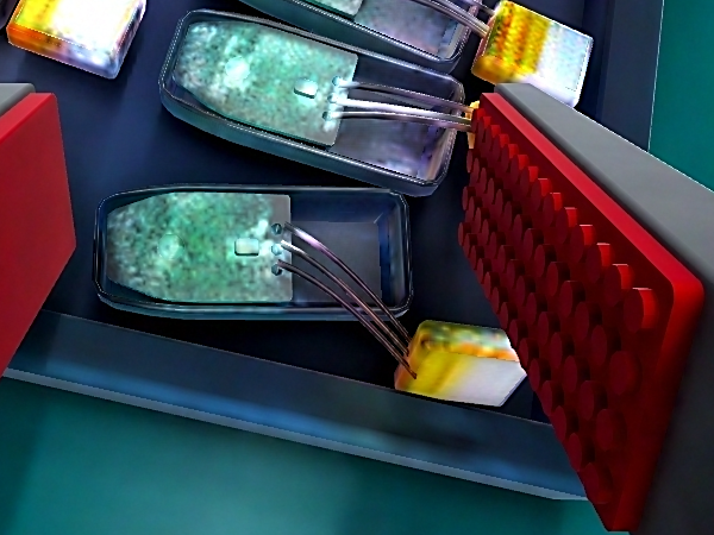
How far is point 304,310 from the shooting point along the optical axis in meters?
0.11

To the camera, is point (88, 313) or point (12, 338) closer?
point (12, 338)

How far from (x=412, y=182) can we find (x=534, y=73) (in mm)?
27

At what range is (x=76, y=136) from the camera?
0.416 ft

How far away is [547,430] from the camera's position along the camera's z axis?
117 mm

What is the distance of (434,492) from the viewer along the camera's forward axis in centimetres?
12.7

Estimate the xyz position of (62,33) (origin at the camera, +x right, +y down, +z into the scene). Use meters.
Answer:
(-0.045, -0.035, 0.117)

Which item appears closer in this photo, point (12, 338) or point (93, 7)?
point (12, 338)

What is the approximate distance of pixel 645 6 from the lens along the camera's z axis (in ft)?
0.46

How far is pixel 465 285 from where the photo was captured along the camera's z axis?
133 millimetres

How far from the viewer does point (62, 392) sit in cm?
12.0

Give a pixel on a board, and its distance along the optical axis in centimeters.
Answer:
(186, 243), 11.1 centimeters

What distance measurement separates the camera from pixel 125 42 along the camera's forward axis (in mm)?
120

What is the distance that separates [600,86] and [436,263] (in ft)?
0.13

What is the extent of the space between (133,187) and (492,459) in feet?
0.23

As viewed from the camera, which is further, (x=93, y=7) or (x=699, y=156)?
(x=699, y=156)

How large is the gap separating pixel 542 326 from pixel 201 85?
0.226 ft

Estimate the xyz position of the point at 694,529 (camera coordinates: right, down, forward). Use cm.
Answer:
(2.2, 1.7, 5.3)
